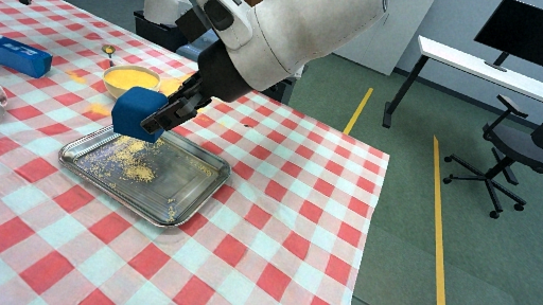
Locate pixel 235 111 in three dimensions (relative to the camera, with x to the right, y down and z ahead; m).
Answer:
(-0.092, -0.106, 0.675)

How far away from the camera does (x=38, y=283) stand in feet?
0.984

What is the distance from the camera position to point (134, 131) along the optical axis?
0.381 metres

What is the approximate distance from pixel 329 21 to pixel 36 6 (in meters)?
1.039

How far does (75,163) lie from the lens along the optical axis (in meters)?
0.430

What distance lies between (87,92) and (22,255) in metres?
0.383

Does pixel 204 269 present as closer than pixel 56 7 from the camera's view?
Yes

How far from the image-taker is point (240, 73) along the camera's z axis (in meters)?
0.297

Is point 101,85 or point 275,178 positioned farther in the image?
point 101,85

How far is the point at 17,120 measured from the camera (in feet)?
1.530

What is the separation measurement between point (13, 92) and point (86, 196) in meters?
0.325

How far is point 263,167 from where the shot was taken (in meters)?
0.543

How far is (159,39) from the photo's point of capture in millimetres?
991

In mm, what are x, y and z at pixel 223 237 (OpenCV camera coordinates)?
(-75, 133, 404)

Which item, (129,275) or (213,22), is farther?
(129,275)

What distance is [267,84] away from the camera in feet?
1.037

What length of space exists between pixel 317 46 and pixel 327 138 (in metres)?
0.439
